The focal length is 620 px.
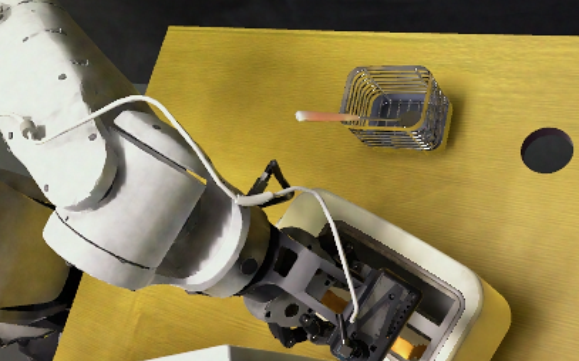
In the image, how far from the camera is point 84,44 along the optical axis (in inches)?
17.88

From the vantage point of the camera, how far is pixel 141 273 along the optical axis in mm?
386

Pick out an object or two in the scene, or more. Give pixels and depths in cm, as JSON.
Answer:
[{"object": "wire utensil holder", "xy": [383, 107], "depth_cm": 81.5}]

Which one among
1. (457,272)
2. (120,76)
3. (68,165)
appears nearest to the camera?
(68,165)

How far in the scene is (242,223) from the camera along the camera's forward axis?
1.367 feet

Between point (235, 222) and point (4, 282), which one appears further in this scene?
point (4, 282)

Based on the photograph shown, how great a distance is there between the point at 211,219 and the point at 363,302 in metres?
0.121

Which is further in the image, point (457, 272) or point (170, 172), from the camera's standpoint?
point (457, 272)

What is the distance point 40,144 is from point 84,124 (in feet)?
0.093

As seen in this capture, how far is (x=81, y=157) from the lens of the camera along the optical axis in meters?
0.360

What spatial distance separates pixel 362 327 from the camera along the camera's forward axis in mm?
405

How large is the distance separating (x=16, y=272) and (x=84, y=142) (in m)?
0.621

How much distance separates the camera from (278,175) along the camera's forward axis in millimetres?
457

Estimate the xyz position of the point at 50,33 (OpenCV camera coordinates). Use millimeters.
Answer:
(-170, -105, 434)

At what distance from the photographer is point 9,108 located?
410mm

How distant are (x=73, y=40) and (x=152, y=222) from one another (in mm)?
161

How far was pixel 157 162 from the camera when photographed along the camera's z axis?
370 mm

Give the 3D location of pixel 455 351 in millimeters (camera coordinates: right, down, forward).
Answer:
(142, 146, 529)
